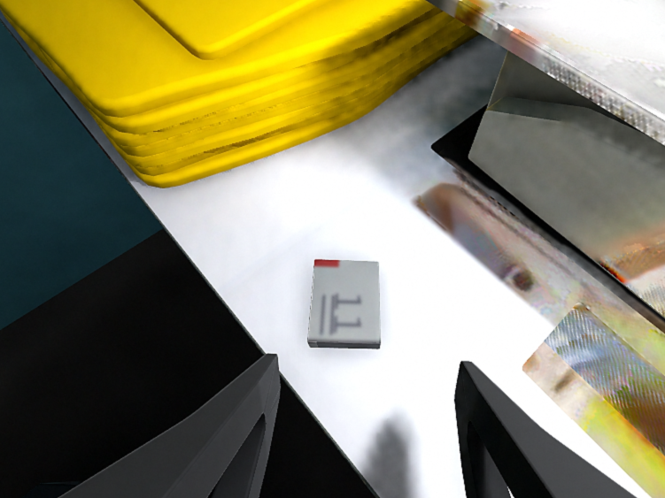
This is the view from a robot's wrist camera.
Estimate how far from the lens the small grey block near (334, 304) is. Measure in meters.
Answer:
Roughly 0.150 m.
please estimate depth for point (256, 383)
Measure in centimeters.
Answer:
9.0 cm or so.
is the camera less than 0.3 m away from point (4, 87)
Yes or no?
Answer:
no
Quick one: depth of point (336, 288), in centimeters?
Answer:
About 15.3 cm from the camera.
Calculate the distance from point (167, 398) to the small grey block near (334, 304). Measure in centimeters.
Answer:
roughly 81.6 cm
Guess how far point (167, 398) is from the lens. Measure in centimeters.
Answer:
Point (167, 398) sits about 84.6 cm away.
